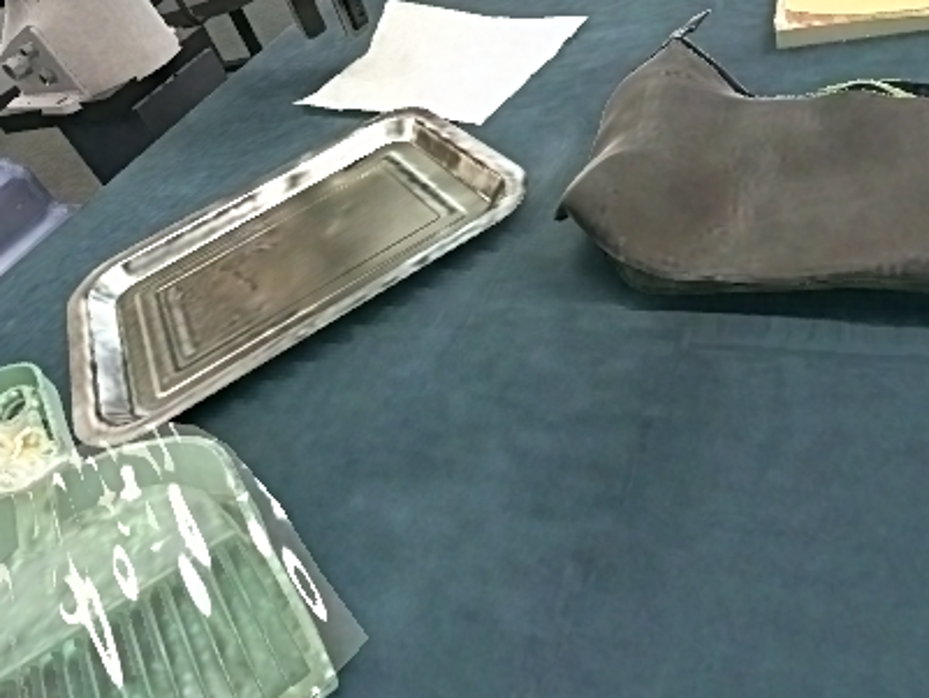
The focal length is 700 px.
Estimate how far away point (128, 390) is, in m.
0.364
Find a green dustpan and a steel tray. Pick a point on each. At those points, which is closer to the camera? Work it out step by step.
Green dustpan: pixel (161, 541), depth ≈ 24.4 cm
Steel tray: pixel (362, 221), depth ≈ 42.0 cm
Compare the depths: 24.4 < 42.0
Answer: green dustpan
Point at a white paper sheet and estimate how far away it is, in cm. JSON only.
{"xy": [462, 47], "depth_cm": 57.3}
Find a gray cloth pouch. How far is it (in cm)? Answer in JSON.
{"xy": [777, 200], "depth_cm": 29.0}
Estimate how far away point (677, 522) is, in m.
0.225
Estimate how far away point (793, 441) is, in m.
0.234
